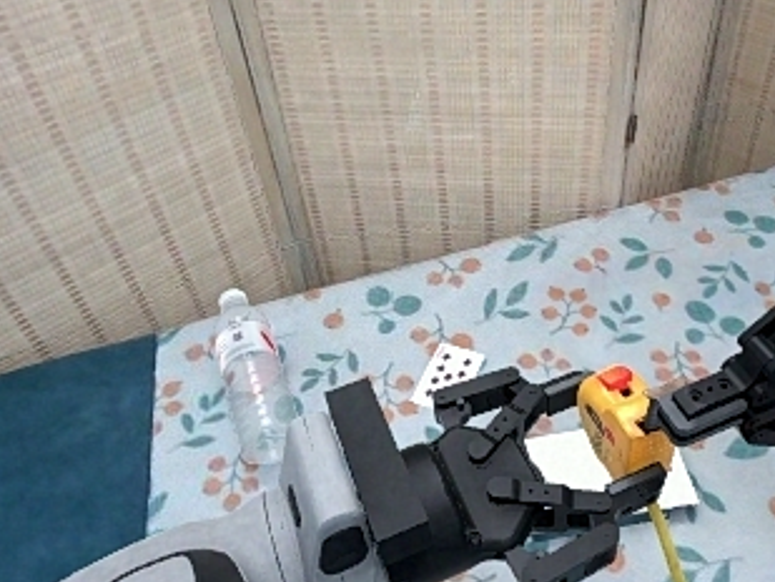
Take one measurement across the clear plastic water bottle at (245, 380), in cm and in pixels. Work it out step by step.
Actual size ~ 6.4 cm
Endpoints: (223, 386), (285, 372)
Size in the image = sqrt((285 - 223)**2 + (386 - 372)**2) = 64 px
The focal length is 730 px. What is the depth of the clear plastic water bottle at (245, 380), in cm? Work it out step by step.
Depth = focal length * actual size / size in the image = 730 * 6.4 / 64 = 73.0 cm
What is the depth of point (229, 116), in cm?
95.5
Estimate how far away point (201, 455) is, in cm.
75.4
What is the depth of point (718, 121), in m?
1.393
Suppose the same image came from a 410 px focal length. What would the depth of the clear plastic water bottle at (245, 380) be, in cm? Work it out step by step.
Depth = focal length * actual size / size in the image = 410 * 6.4 / 64 = 41.0 cm
